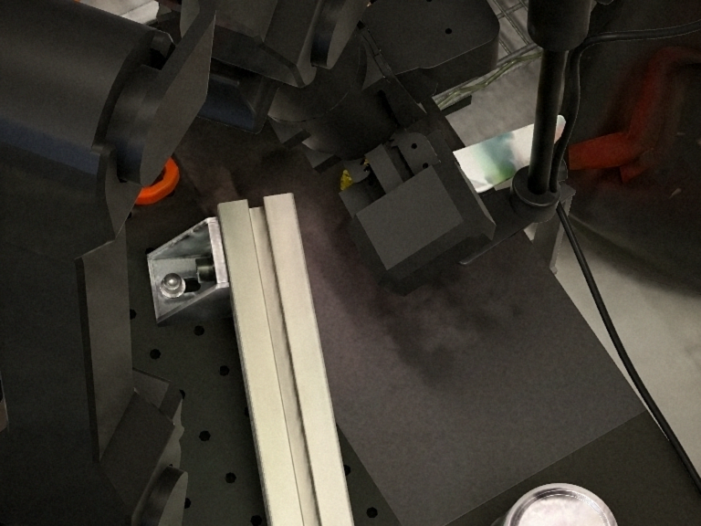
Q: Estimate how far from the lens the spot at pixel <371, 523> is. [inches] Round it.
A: 39
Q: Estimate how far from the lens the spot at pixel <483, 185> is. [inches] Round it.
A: 43
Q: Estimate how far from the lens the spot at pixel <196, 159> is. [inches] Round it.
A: 43
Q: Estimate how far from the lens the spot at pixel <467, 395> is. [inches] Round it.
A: 41
